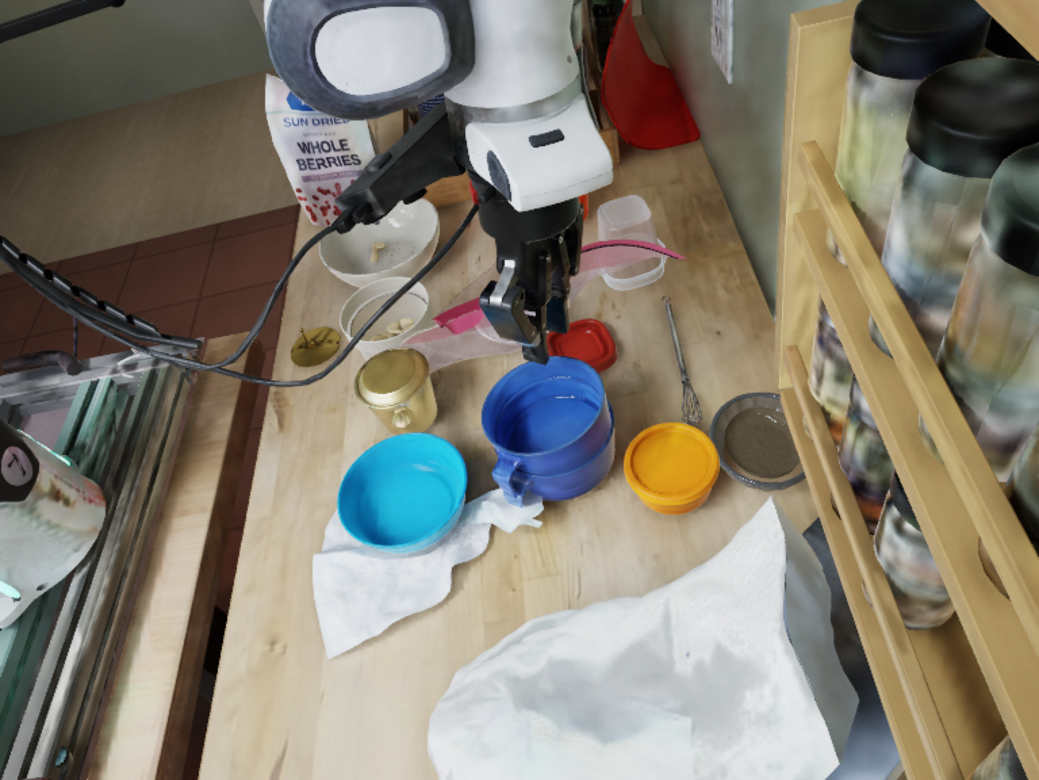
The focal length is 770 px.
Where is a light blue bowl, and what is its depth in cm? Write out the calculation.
Pixel: (387, 508)
Endpoints: (338, 492), (465, 492)
Size in the image = 465 − 338 = 127 px
Actual size ≈ 11.1 cm
Distance from the camera = focal length × actual size ÷ size in the image = 770 × 11.1 ÷ 127 = 67.3 cm
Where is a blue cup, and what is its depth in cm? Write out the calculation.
Pixel: (574, 413)
Endpoints: (492, 444), (604, 388)
Size in the image = √((604 − 492)² + (444 − 388)²) = 125 px
Actual size ≈ 10.7 cm
Distance from the camera = focal length × actual size ÷ size in the image = 770 × 10.7 ÷ 125 = 65.9 cm
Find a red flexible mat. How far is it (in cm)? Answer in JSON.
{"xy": [650, 91], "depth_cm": 103.3}
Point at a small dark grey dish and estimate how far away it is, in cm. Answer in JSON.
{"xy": [750, 415], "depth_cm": 67.6}
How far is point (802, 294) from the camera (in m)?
0.40
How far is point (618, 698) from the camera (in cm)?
45.4
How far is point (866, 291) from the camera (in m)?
0.27
